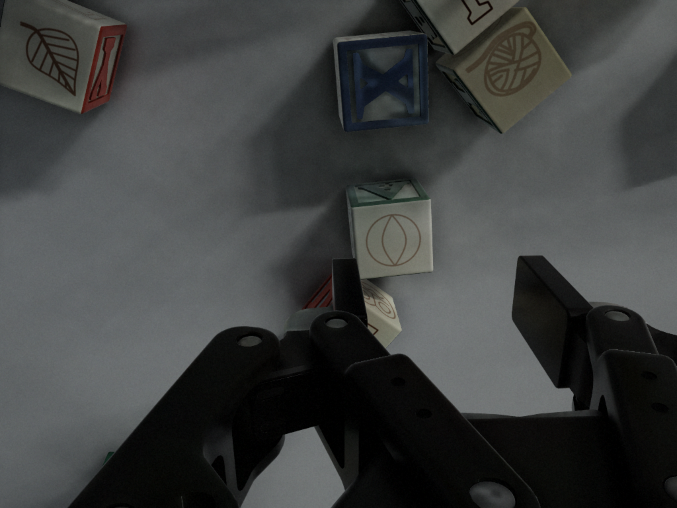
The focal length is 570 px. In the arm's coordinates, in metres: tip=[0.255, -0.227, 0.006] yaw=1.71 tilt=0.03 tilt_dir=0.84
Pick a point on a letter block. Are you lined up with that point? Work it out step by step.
Letter block: pixel (391, 92)
Going straight down, the gripper lands at: (407, 231)
Error right in the image: about -0.008 m
Error up in the image: about 0.051 m
Image right, in the arm's axes = (cos(yaw), sin(yaw)) = (cos(1.71), sin(1.71)) = (-0.139, 0.990)
Image up, in the arm's axes = (-sin(yaw), cos(yaw)) = (-0.990, -0.139)
Move = error right * image right + error up * image up = -0.008 * (-0.139, 0.990) + 0.051 * (-0.990, -0.139) = (-0.049, -0.015) m
Target = tip + move = (0.255, -0.227) + (-0.049, -0.015) = (0.206, -0.242) m
Distance to move = sqrt((-0.049)^2 + (-0.015)^2) = 0.051 m
Lined up (within 0.02 m)? 0.051 >= 0.02, so no
